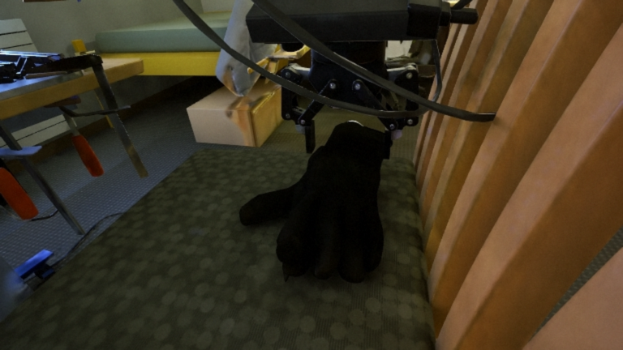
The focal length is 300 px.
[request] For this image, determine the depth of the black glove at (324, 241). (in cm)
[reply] ~26.3 centimetres
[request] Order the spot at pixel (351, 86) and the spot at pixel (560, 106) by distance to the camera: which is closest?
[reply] the spot at pixel (560, 106)
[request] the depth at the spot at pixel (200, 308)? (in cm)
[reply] ~27.5 centimetres
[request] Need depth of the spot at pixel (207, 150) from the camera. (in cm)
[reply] ~56.6 centimetres
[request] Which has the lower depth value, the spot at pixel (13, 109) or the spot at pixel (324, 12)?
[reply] the spot at pixel (324, 12)
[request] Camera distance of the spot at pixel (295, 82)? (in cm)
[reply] ~32.2 centimetres
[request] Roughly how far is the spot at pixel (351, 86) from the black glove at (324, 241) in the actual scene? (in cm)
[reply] ~16.0 centimetres
